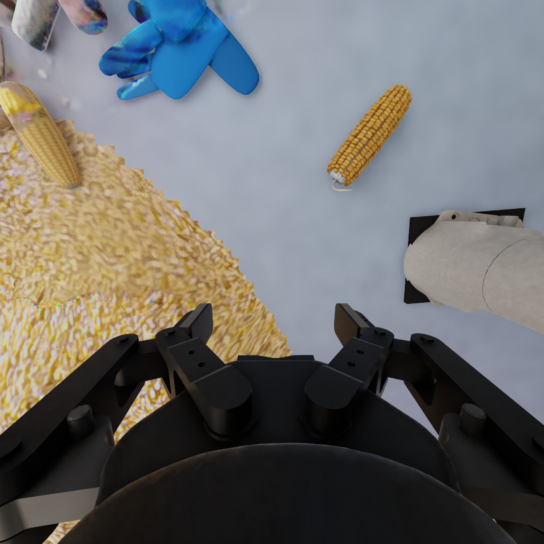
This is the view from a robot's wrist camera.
depth reading for the yellow corn ear near x=351, y=156 - 32.2 centimetres
depth reading for point x=228, y=278 - 40.7 centimetres
depth reading for point x=35, y=311 - 35.0 centimetres
depth reading for point x=231, y=364 - 7.9 centimetres
depth reading for point x=283, y=448 - 2.5 centimetres
depth reading for point x=150, y=460 - 4.7 centimetres
point x=476, y=304 depth estimate - 29.9 centimetres
point x=312, y=414 depth estimate - 5.3 centimetres
